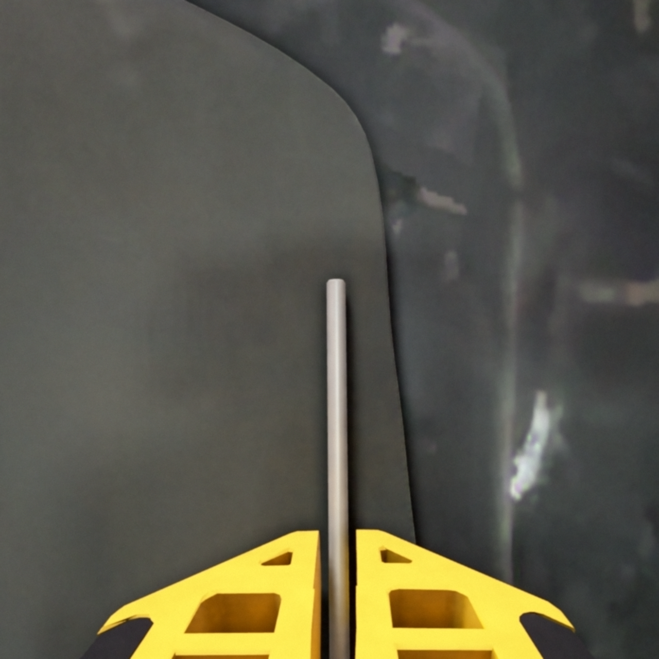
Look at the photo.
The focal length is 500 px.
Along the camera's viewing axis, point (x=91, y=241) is 9.7 centimeters out.
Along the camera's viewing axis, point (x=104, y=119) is 9.9 centimeters out.
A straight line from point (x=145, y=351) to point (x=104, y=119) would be 4.7 centimeters long.
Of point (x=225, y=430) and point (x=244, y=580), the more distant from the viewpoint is point (x=225, y=430).
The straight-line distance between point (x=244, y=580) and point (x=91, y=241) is 6.9 centimeters.
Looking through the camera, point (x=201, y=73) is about 10.0 centimeters away.
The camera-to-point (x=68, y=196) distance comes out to 9.8 centimeters.
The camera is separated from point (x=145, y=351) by 9.6 centimeters.
